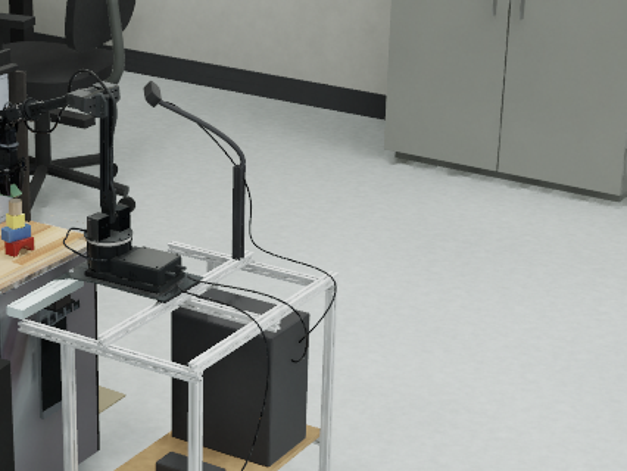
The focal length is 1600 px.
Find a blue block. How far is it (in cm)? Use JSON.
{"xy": [6, 236], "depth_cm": 344.5}
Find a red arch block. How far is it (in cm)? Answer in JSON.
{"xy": [28, 243], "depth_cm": 347.5}
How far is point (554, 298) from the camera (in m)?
4.673
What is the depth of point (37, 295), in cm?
321.1
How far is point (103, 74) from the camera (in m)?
5.147
